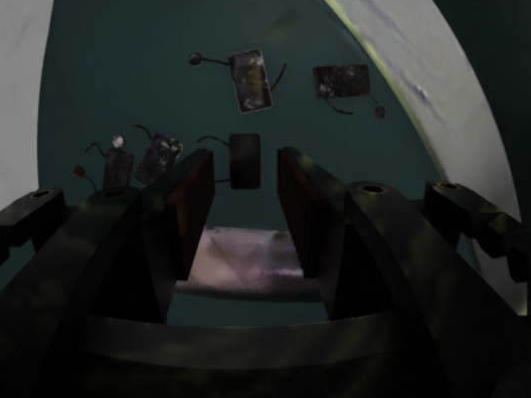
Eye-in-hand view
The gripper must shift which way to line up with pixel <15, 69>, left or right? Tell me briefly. left
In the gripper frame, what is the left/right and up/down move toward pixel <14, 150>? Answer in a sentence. Adjust 16.3 cm to the left and 1.4 cm up.
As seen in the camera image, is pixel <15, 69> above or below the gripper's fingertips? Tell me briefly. Pixel <15, 69> appears above the gripper's fingertips in the camera image.
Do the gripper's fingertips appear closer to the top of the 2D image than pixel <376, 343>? Yes.
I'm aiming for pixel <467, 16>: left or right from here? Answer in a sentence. It's right for pixel <467, 16>.
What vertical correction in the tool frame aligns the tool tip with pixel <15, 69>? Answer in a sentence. Pixel <15, 69> is 6.9 cm up.
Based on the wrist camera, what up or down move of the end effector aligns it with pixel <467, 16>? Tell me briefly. Estimate: 10.5 cm up.
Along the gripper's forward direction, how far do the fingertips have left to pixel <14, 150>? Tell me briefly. Pixel <14, 150>: 2.1 cm.
